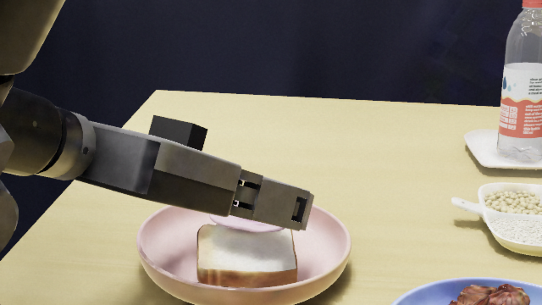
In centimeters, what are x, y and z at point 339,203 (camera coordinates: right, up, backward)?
(8.1, -6.1, -90.2)

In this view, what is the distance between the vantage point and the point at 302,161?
102.8cm

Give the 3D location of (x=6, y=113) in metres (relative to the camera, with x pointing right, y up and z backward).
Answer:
(-0.151, 0.022, -0.434)

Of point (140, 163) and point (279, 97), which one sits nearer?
point (140, 163)

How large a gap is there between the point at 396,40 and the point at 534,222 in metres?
0.821

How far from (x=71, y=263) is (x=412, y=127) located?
0.603 metres

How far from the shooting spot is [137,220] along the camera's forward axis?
84.9 cm

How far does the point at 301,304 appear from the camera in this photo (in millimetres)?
694

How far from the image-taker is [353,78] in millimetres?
1620

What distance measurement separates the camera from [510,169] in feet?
3.334

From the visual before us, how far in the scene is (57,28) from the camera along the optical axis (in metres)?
1.643

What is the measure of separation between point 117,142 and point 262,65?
1128mm

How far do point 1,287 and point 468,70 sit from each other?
1.139 m

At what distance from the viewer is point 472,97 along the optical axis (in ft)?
5.289

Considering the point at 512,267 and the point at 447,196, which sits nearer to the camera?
the point at 512,267

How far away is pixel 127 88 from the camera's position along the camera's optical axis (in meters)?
1.689

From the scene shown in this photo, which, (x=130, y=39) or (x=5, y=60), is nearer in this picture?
(x=5, y=60)
